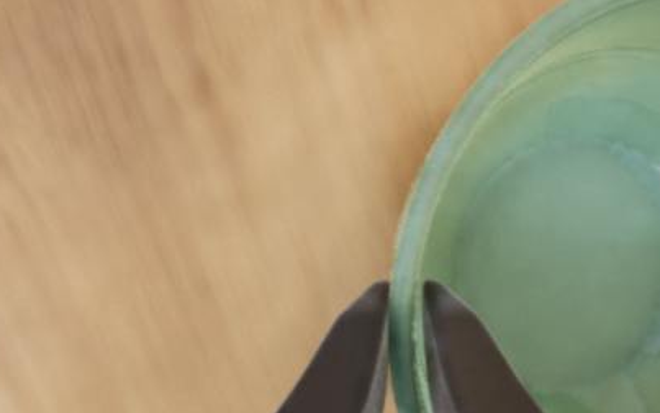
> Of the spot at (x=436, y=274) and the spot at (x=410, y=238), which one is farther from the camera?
the spot at (x=436, y=274)
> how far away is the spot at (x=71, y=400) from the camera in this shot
around 22.3 cm
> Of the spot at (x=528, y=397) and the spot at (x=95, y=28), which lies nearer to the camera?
the spot at (x=528, y=397)
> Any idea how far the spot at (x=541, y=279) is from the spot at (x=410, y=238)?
around 9.7 cm
